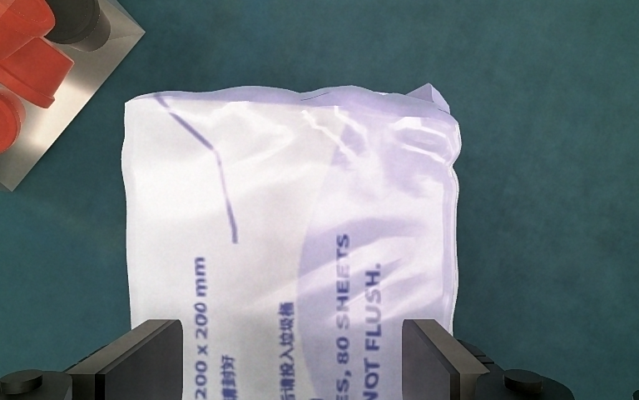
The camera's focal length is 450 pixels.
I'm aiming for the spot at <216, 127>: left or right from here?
Left.
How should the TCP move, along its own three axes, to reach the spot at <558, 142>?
Right by 13.4 cm, up by 7.0 cm, forward by 13.4 cm.
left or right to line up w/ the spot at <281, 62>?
Left.
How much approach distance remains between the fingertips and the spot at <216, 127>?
2.8 cm.
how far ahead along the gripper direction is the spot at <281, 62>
13.2 cm.
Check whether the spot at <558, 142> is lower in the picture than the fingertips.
No.
